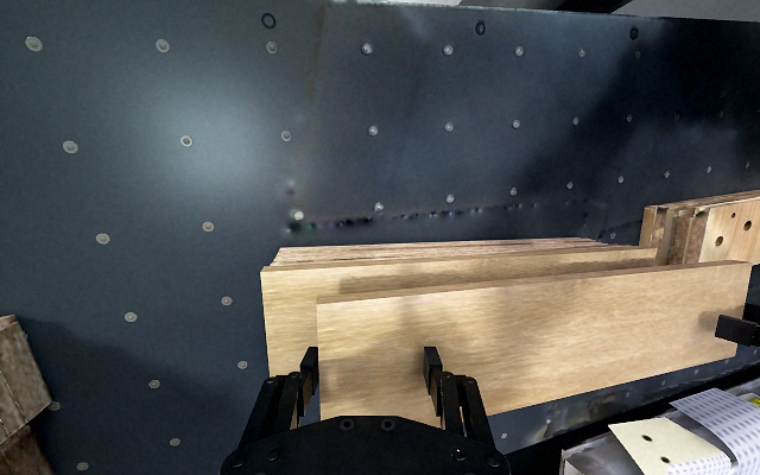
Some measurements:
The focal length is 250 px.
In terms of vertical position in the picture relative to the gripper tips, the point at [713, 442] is further down.
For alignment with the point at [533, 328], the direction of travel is right.
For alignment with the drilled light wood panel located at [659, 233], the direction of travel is right.
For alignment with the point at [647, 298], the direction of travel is right.
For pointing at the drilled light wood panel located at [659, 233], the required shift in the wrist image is up.
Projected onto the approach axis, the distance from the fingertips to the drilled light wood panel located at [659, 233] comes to 21 cm.
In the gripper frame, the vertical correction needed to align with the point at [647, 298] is 2 cm up.
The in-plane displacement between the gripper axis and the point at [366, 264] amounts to 1 cm left and 5 cm up.
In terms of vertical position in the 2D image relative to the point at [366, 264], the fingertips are further down.
